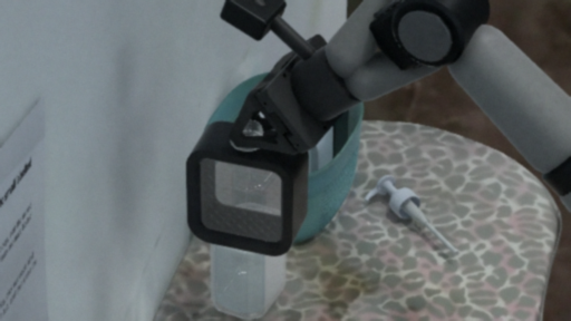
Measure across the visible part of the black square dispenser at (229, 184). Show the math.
True span ≈ 11.4 cm
Edge pixels: (186, 175), (307, 201)
Span in the image = sqrt((307 - 186)^2 + (201 - 175)^2) = 124 px
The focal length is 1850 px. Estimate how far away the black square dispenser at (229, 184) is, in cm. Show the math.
Depth = focal length * true span / span in the image = 1850 * 11.4 / 124 = 170.1 cm
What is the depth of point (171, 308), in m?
1.925
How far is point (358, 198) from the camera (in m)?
2.081
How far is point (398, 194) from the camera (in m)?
2.038
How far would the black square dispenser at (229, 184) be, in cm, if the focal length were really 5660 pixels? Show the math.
Depth = focal length * true span / span in the image = 5660 * 11.4 / 124 = 520.4 cm
